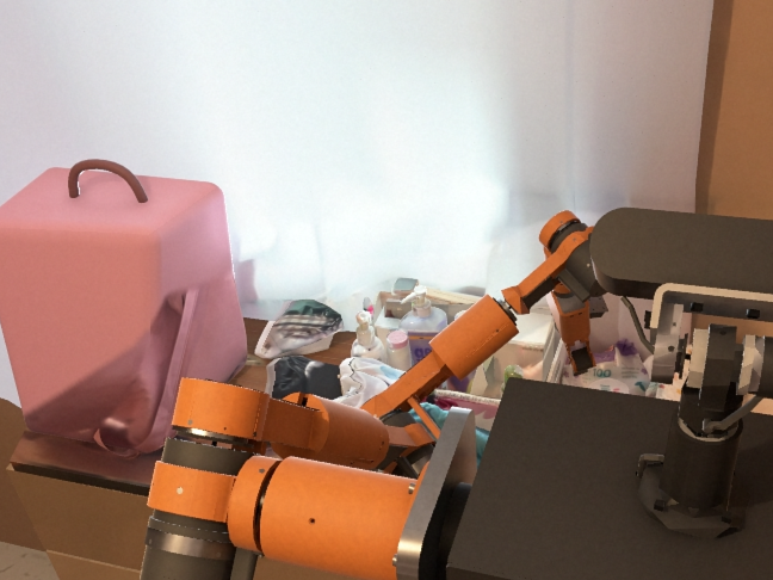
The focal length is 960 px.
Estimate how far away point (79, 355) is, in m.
1.50
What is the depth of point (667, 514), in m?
0.59
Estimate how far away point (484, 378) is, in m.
1.43
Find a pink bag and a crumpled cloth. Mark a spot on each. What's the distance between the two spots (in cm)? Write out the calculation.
Pink bag: pixel (93, 365), depth ≈ 150.3 cm
Crumpled cloth: pixel (294, 331), depth ≈ 167.3 cm
Gap in the image plane ≈ 30.5 cm
Depth gap = 167.3 - 150.3 = 17.0 cm
Straight-line distance = √(gap in the image plane² + depth gap²) = √(30.5² + 17.0²) = 34.9 cm
